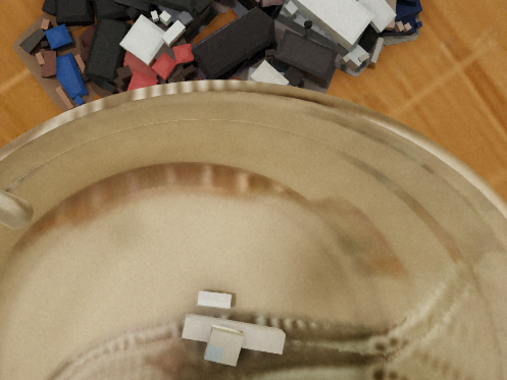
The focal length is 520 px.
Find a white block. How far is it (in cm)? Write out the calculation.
Location: (220, 304)
Endpoints: (197, 298), (230, 302)
Apparent span = sqrt((230 - 197)**2 + (302 - 298)**2) = 33 px
Real span ~ 1.6 cm
Depth = focal length * real span / apparent span = 520 * 1.6 / 33 = 25.2 cm
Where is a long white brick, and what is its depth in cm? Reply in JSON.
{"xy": [275, 336], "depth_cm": 25.0}
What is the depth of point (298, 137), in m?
0.176
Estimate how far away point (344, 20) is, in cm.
24.0
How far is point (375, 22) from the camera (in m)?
0.247
